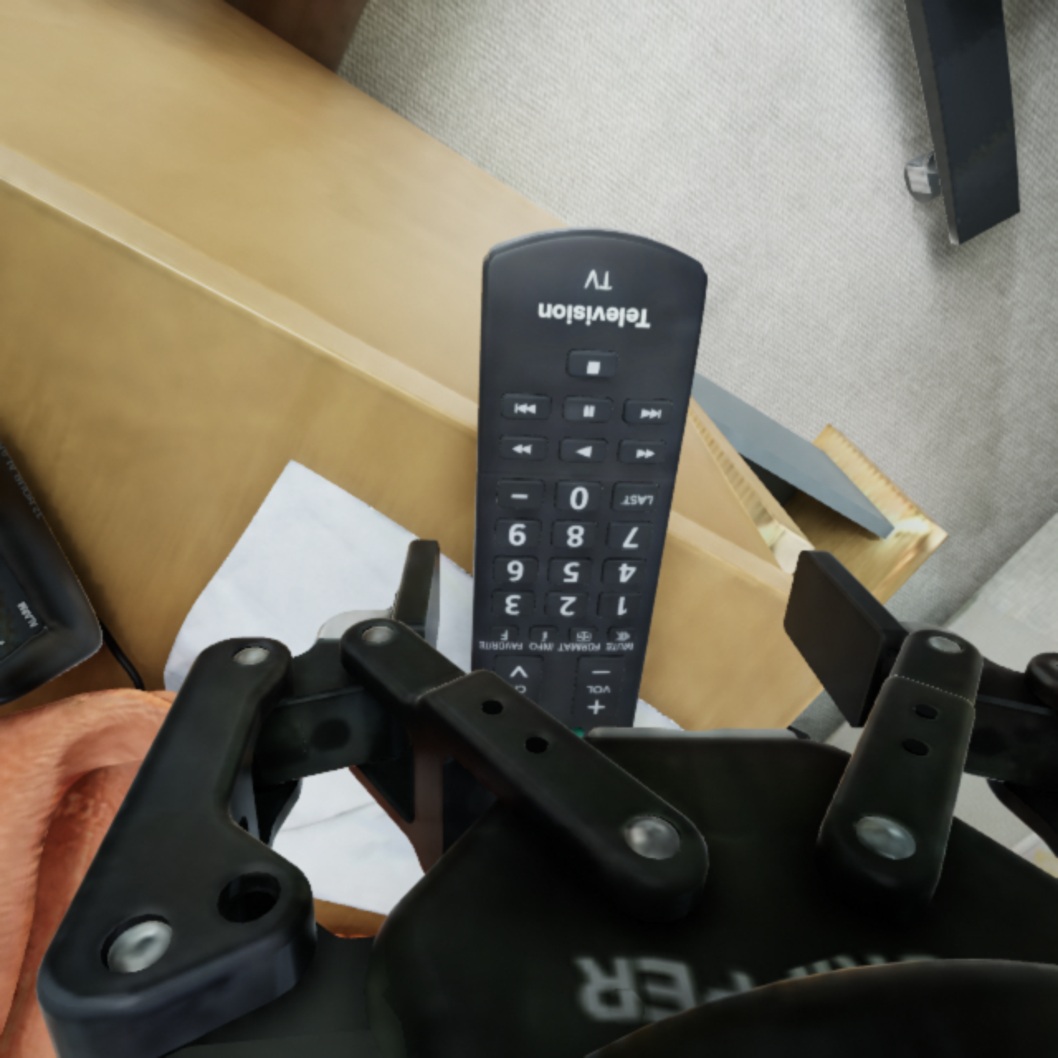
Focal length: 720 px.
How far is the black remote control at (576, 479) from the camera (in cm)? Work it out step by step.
Real span ~ 4.9 cm
Endpoints: (476, 465), (672, 493)
Span in pixels = sqrt((672 - 476)**2 + (493 - 465)**2) = 198 px
Distance from the camera = focal length * real span / span in pixels = 720 * 4.9 / 198 = 17.8 cm
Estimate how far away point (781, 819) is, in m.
0.089
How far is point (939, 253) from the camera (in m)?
0.921
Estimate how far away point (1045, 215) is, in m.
0.906
